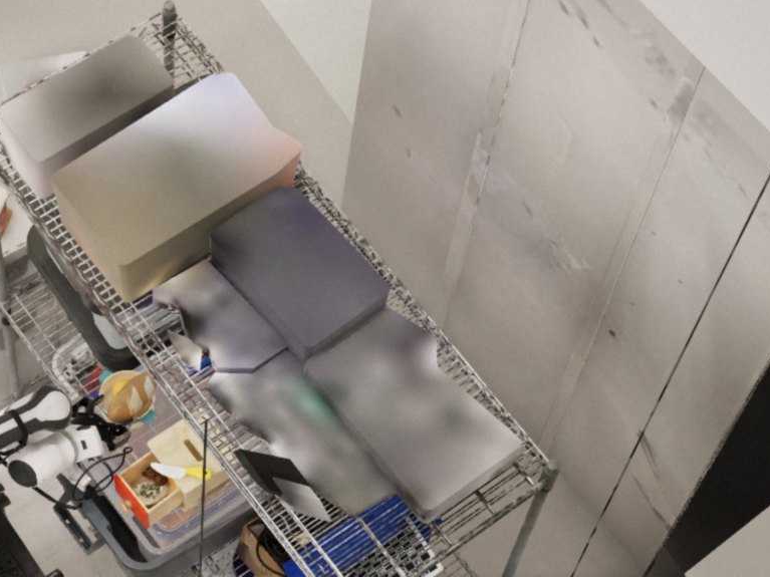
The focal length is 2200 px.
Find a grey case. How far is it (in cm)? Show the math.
Location: (387, 368)
Endpoints: (351, 330), (476, 489)
Size in pixels = √((476 − 351)² + (489 − 330)²) = 202 px
Real size ≈ 41.0 cm
Depth = focal length × real size ÷ size in pixels = 2200 × 41.0 ÷ 202 = 446.5 cm
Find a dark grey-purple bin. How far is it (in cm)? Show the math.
Location: (263, 240)
Endpoints: (254, 308), (340, 232)
Size in pixels = √((340 − 254)² + (308 − 232)²) = 115 px
Real size ≈ 23.3 cm
Depth = focal length × real size ÷ size in pixels = 2200 × 23.3 ÷ 115 = 445.7 cm
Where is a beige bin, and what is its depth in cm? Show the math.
Location: (198, 168)
Endpoints: (80, 245), (270, 123)
Size in pixels = √((270 − 80)² + (245 − 123)²) = 226 px
Real size ≈ 46.2 cm
Depth = focal length × real size ÷ size in pixels = 2200 × 46.2 ÷ 226 = 449.7 cm
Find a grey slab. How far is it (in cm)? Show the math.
Location: (219, 310)
Endpoints: (176, 276), (260, 368)
Size in pixels = √((260 − 176)² + (368 − 276)²) = 125 px
Real size ≈ 26.5 cm
Depth = focal length × real size ÷ size in pixels = 2200 × 26.5 ÷ 125 = 466.4 cm
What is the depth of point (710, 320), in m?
4.832
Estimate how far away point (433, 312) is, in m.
6.161
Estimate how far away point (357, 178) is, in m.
6.071
